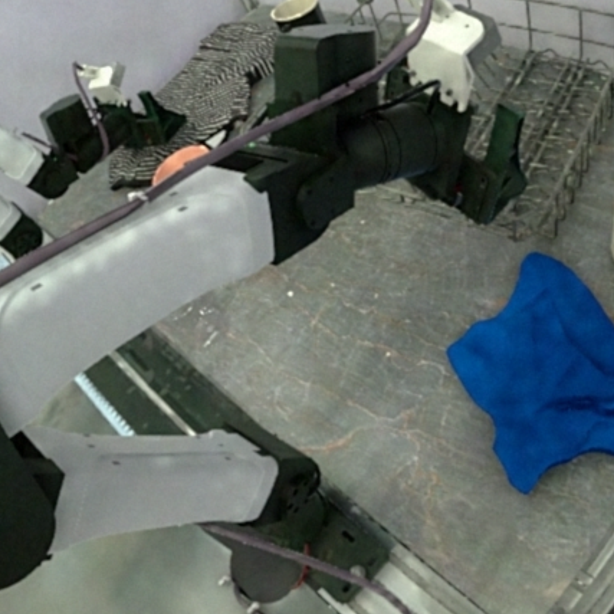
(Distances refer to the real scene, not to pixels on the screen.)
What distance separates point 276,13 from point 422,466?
0.803 metres

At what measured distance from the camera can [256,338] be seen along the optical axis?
0.700 metres

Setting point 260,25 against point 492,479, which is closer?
point 492,479

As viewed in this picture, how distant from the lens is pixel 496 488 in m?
0.505

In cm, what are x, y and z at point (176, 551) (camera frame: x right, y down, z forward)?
(-14.6, 27.1, 57.8)

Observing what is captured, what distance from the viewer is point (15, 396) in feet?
0.724

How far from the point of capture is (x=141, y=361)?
744 millimetres

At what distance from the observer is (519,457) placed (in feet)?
1.581

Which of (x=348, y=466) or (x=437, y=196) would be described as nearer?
(x=437, y=196)

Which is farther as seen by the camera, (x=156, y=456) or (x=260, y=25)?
(x=260, y=25)

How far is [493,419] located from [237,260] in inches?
13.02

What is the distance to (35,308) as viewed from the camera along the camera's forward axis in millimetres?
226

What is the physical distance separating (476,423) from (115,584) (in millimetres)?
449

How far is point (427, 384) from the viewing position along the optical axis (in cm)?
58.8

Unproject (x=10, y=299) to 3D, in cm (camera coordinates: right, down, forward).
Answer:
(-12.9, -0.6, 22.4)

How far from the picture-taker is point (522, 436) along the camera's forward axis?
49.0 centimetres

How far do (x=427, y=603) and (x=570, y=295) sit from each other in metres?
0.347

